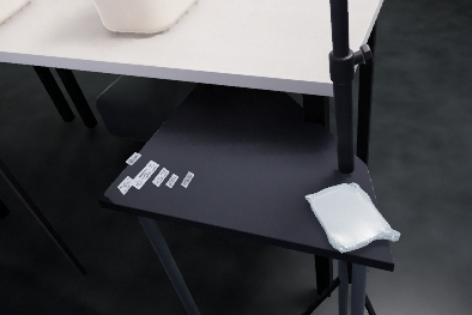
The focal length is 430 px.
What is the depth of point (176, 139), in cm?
80.3
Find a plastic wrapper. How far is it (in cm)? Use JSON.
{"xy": [345, 209], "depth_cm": 62.3}
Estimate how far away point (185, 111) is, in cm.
86.5
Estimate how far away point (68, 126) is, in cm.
198.7
